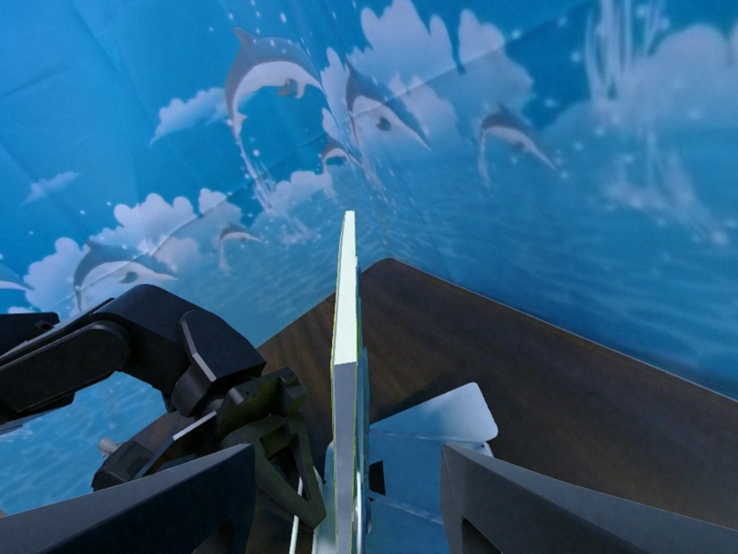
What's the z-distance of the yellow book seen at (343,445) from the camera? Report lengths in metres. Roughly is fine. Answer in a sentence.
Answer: The camera sees the yellow book seen at (343,445) at a depth of 0.11 m.
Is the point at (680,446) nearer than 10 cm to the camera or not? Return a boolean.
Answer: False
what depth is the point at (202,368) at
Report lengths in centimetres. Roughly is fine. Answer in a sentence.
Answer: The point at (202,368) has a depth from the camera of 28 cm.
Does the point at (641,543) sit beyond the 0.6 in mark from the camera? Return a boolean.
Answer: True
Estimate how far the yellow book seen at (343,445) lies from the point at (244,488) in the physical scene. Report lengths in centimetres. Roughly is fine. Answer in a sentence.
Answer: The distance of the point at (244,488) from the yellow book seen at (343,445) is about 4 cm.
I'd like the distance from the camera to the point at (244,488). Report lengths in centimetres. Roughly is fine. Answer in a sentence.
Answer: The point at (244,488) lies at roughly 7 cm from the camera.
